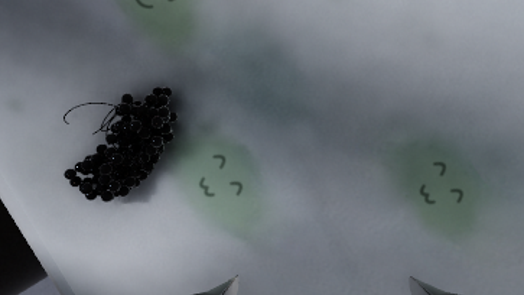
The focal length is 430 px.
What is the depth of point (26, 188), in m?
0.243
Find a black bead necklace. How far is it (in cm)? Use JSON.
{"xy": [124, 127], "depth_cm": 22.4}
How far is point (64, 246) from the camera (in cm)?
24.2
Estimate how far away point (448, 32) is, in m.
0.244
